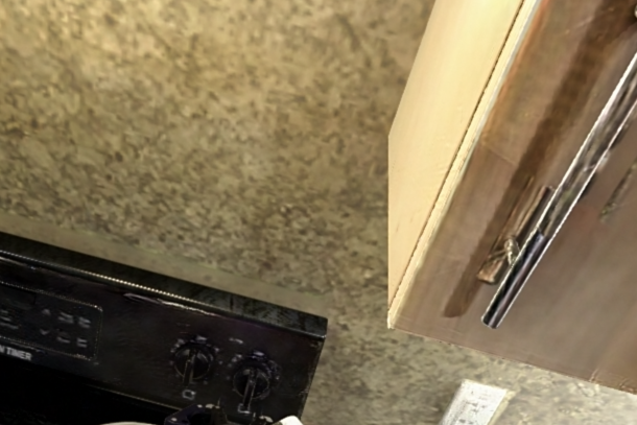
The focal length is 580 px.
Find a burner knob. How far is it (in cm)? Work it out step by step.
Pixel: (250, 380)
Edge pixels: (243, 367), (258, 397)
Size in the image = √((258 − 243)² + (397 − 367)²) = 34 px
True size ≈ 4.3 cm
Distance = focal length × true size / size in the image = 580 × 4.3 / 34 = 73.4 cm
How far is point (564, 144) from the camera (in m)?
0.287
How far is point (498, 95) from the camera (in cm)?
27.8
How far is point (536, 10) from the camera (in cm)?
25.4
